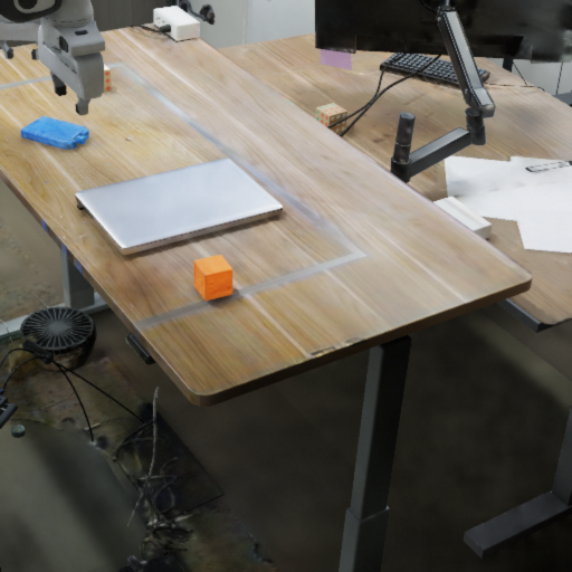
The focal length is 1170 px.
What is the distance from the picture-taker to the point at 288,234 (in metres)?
2.312

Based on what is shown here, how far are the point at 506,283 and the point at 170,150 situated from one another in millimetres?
829

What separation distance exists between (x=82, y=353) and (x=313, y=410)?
2.193 feet

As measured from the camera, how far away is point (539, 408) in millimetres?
3271

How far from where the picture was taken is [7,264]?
12.335ft

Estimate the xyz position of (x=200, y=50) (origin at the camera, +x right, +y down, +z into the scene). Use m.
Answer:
(-0.224, -0.615, 3.062)

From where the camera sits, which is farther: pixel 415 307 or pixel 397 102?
pixel 397 102

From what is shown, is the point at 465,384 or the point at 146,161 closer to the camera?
the point at 146,161

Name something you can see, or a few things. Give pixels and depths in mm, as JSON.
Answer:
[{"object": "flat blue container", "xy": [50, 129], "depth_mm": 2599}, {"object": "silver laptop", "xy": [114, 211], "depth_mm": 2306}, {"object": "white power strip box", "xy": [183, 28], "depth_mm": 3089}, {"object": "orange cube", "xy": [220, 282], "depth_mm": 2098}]

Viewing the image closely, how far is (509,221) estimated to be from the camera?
103.30 inches

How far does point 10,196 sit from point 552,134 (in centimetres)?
199.9

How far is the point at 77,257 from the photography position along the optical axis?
2.207 metres

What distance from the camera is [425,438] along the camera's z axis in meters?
3.143

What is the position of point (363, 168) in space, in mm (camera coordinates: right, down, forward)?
(170, -258, 2557)

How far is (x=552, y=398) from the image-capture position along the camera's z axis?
3.312 metres

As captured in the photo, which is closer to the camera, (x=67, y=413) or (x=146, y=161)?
(x=146, y=161)

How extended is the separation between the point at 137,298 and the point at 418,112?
125.2cm

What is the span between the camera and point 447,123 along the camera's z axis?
119.39 inches
